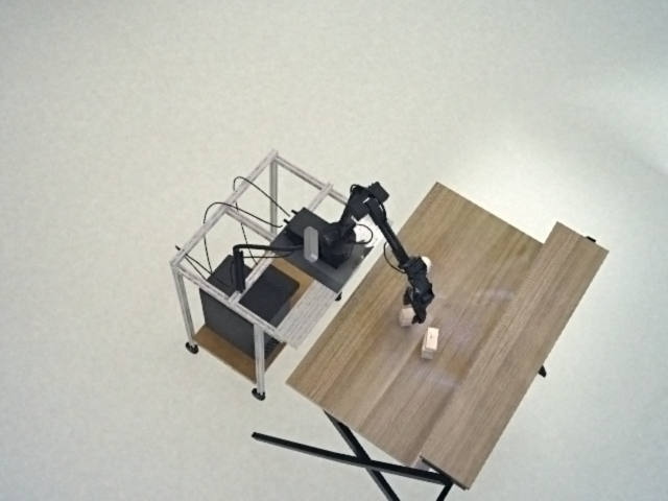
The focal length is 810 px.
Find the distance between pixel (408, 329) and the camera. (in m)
about 2.25 metres
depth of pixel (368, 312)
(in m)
about 2.27 metres
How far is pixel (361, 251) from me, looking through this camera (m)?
about 2.36 metres
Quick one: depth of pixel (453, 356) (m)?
about 2.22 metres
